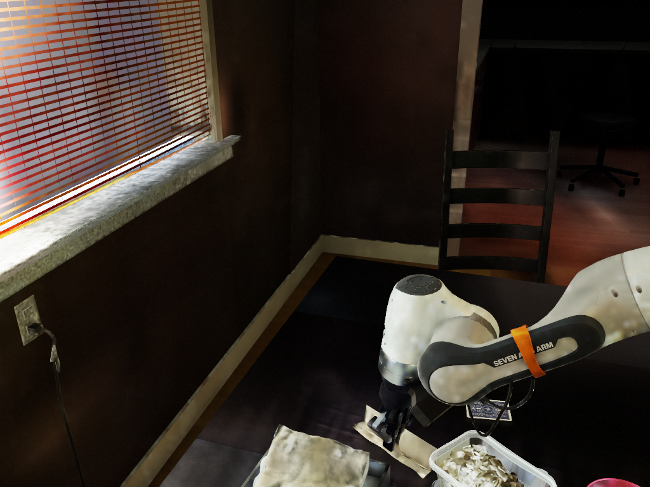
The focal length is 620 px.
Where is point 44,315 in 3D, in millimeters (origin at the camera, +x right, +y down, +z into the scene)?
(-689, 177, 1531)

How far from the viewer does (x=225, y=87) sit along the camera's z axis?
233.3 cm

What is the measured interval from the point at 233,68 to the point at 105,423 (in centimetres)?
135.7

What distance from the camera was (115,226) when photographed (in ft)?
5.72

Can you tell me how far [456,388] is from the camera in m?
0.87

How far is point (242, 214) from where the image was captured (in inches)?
103.06

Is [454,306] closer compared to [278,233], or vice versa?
[454,306]

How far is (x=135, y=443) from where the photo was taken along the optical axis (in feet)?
6.56

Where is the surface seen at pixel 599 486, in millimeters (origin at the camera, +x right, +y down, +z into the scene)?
(461, 407, 1045)

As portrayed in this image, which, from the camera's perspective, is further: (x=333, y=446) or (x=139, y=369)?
(x=139, y=369)

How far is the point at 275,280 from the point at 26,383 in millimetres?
1674

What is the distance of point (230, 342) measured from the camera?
8.647 feet

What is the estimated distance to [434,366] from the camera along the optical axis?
879 mm

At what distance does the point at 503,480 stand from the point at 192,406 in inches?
59.68

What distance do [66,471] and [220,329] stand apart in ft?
3.05

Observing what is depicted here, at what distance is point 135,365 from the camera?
1.95m
